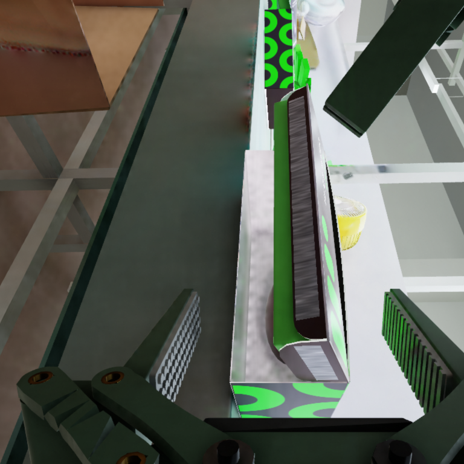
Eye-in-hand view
Does the spot at 101,215 sit on the left-hand side of the gripper in this picture?
Answer:
yes
Ignoring left-right and up-down, how far ahead of the fingers along the tool axis is the spot at 101,215 in mm? Answer in a sentence.
Answer:
The remaining forward travel before the fingers are even with the spot at 101,215 is 198 mm.
Distance of the spot at 225,101 from the gripper fingertips in mm? Answer in a sentence.
Answer:
The straight-line distance between the gripper tips and the spot at 225,101 is 276 mm.
Does the spot at 202,206 appear on the right-hand side relative to the gripper?
Answer:
no
Give the along-axis distance from the fingertip plane to the spot at 202,206. (Unit: mm) Answer in a sentence.
Answer:
The gripper's remaining advance to be level with the spot at 202,206 is 120 mm.
